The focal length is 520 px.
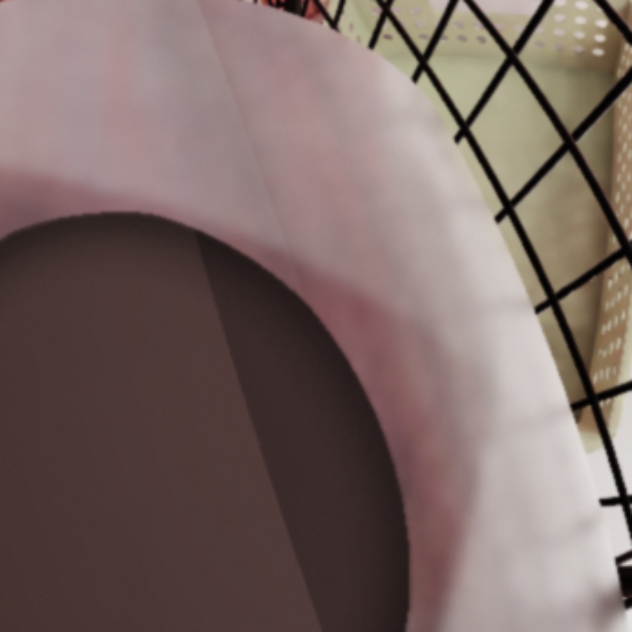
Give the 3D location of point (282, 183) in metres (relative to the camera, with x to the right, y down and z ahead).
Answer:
(-0.001, -0.005, 0.020)

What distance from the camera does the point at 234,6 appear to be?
24 mm

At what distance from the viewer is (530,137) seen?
344 mm

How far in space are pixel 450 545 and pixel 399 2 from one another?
400 millimetres

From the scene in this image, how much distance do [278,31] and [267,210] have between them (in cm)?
1.3

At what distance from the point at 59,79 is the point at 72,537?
0.02 metres

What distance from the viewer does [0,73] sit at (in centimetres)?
1.7

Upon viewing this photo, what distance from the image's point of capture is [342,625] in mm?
21

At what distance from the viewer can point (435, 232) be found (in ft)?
0.08

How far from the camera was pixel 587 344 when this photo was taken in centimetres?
30.5

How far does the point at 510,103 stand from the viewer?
1.161ft

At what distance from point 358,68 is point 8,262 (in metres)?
0.02

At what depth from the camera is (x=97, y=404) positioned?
0.02m

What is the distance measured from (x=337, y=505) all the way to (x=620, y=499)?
0.04 metres

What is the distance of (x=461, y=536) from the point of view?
0.02 meters

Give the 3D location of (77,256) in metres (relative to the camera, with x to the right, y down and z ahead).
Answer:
(-0.011, -0.003, 0.023)

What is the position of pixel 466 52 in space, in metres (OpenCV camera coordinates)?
(0.116, -0.212, 0.367)
